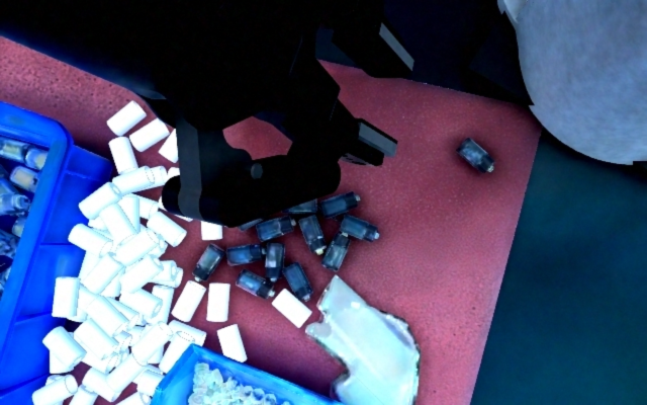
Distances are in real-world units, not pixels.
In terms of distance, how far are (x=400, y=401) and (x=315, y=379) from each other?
0.057m

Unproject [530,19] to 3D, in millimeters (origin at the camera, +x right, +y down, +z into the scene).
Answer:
(128, -113, 290)

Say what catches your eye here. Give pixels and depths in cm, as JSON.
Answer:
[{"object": "white sleeve", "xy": [118, 383], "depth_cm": 29.9}, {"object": "pale flat sheet", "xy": [366, 328], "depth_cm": 30.8}, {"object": "small dark cylinder", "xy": [477, 154], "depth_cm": 30.6}]

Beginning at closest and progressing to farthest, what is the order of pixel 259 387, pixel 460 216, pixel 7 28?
1. pixel 7 28
2. pixel 259 387
3. pixel 460 216

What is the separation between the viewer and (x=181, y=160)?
130 mm

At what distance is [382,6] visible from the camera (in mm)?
176

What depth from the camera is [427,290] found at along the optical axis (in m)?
0.310

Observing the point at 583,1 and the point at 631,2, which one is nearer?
the point at 631,2

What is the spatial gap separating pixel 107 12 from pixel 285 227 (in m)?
0.235

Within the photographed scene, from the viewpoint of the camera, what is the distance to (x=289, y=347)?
31.5 cm

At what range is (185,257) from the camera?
0.329 metres

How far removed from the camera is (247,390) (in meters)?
0.297

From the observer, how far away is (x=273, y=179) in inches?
5.52

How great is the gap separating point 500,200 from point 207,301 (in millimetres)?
211

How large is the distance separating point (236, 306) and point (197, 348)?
4.7cm

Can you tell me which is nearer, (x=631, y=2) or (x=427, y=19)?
(x=631, y=2)

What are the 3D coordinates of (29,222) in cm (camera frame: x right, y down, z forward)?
(-16.9, 1.1, 26.9)

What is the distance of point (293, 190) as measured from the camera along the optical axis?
149 mm
